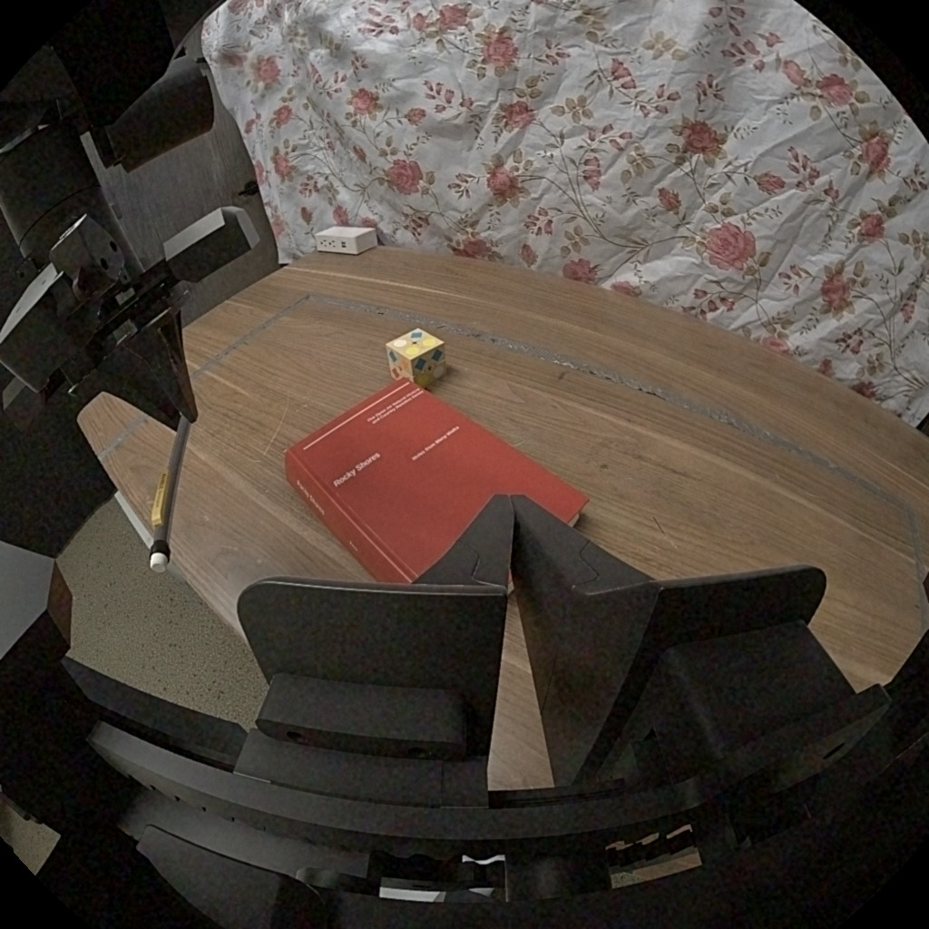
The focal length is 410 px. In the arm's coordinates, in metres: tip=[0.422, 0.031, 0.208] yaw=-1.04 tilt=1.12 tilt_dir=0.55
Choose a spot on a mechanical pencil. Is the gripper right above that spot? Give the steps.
Mechanical pencil: pixel (170, 482)
Spot straight below the gripper: (490, 671)
Error right in the image ≈ -0.162 m
Error up in the image ≈ 0.040 m
Image right, in the arm's axes = (cos(yaw), sin(yaw)) = (cos(-1.04), sin(-1.04)) = (0.506, -0.862)
Image up, in the arm's axes = (-sin(yaw), cos(yaw)) = (0.862, 0.506)
Move = error right * image right + error up * image up = -0.162 * (0.506, -0.862) + 0.040 * (0.862, 0.506) = (-0.047, 0.160) m
New position = tip + move = (0.422, 0.031) + (-0.047, 0.160) = (0.375, 0.191) m
Length of the move = sqrt((-0.047)^2 + 0.160^2) = 0.167 m
Lined up (within 0.02 m)? 0.167 >= 0.02, so no
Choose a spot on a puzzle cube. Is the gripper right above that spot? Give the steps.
Puzzle cube: pixel (426, 366)
Spot straight below the gripper: (490, 671)
Error right in the image ≈ -0.064 m
Error up in the image ≈ 0.321 m
Image right, in the arm's axes = (cos(yaw), sin(yaw)) = (cos(-1.04), sin(-1.04)) = (0.506, -0.862)
Image up, in the arm's axes = (-sin(yaw), cos(yaw)) = (0.862, 0.506)
Move = error right * image right + error up * image up = -0.064 * (0.506, -0.862) + 0.321 * (0.862, 0.506) = (0.244, 0.218) m
New position = tip + move = (0.422, 0.031) + (0.244, 0.218) = (0.666, 0.249) m
Length of the move = sqrt(0.244^2 + 0.218^2) = 0.327 m
Lined up (within 0.02 m)? 0.327 >= 0.02, so no
